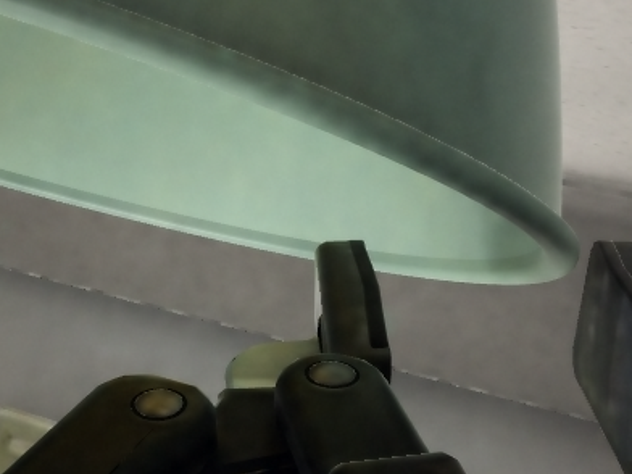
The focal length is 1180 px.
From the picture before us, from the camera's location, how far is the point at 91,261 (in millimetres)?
619

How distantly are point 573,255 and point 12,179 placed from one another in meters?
0.139

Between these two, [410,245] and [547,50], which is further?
[410,245]

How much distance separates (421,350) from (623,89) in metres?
0.207

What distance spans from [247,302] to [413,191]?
392 mm

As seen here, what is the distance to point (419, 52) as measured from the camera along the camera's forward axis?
10.5 centimetres

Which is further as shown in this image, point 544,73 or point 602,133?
point 602,133

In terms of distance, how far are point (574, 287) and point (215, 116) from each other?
34.3 cm

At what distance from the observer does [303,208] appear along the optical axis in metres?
0.223

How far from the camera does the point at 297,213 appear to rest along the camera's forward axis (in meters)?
0.224

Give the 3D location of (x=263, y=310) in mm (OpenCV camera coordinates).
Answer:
(-26, 36, 586)

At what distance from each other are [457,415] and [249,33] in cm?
49.0

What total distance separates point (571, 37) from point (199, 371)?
321 mm

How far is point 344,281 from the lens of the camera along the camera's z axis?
0.153 metres

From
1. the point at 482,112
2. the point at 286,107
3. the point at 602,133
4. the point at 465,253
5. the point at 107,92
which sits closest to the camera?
the point at 286,107

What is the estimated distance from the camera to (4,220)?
64.0cm

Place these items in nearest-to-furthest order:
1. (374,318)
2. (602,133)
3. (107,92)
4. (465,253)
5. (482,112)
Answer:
(482,112) < (374,318) < (465,253) < (107,92) < (602,133)

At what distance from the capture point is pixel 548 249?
0.428 feet

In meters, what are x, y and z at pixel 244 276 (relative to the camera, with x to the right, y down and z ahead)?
(-0.036, 0.020, 0.592)

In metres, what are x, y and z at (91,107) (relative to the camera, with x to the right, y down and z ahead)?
(-0.045, -0.026, 0.237)

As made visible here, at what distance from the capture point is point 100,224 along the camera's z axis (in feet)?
2.039

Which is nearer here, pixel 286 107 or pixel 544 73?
pixel 286 107

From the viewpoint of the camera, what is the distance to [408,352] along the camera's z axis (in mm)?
561
